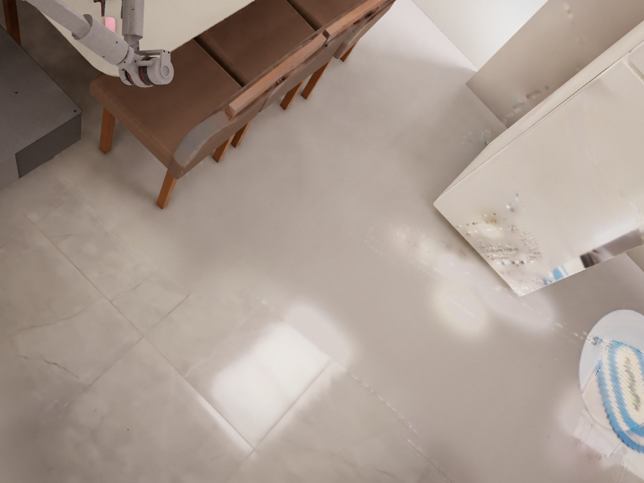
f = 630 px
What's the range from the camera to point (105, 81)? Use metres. about 2.22 m
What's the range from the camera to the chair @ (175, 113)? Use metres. about 2.28 m
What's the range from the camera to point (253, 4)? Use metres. about 2.57 m
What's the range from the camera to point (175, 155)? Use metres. about 2.16 m
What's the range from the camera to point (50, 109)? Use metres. about 2.20 m
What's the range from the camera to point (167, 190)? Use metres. about 2.48 m
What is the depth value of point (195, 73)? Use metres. about 2.36 m
